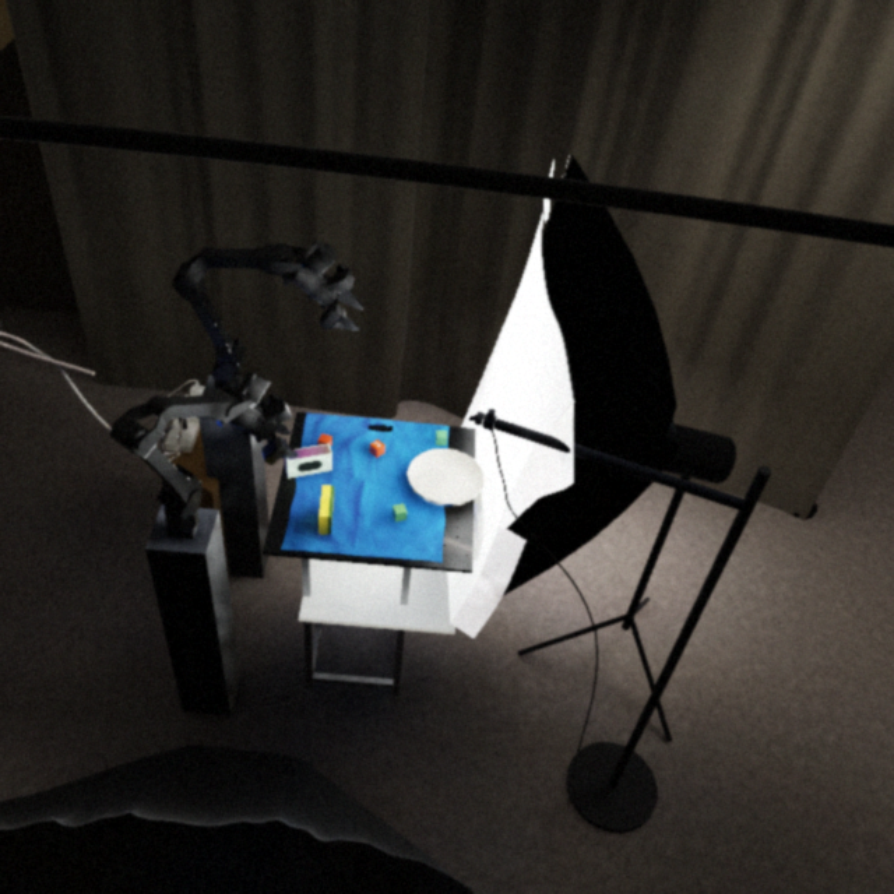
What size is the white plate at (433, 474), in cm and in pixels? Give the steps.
Physical size: about 20.0 cm
Edges: (407, 477), (484, 477)
Size in the image = 484 - 407 = 77 px
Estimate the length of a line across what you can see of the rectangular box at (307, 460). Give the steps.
Physical size: about 12.1 cm
Edges: (284, 465), (332, 456)
Size in the image = sqrt((332 - 284)^2 + (465 - 456)^2) = 49 px
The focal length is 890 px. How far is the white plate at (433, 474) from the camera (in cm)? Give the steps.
Distance from the camera = focal length * physical size / size in the image = 890 * 20.0 / 77 = 231.2 cm
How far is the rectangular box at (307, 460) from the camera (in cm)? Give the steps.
Distance from the camera = focal length * physical size / size in the image = 890 * 12.1 / 49 = 219.8 cm
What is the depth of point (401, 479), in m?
2.30
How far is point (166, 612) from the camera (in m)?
2.25
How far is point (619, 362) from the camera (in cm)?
220.9
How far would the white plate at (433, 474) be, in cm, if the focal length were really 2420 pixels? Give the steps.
Distance from the camera = focal length * physical size / size in the image = 2420 * 20.0 / 77 = 628.6 cm
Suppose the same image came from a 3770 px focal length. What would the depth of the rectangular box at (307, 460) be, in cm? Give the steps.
Distance from the camera = focal length * physical size / size in the image = 3770 * 12.1 / 49 = 931.0 cm
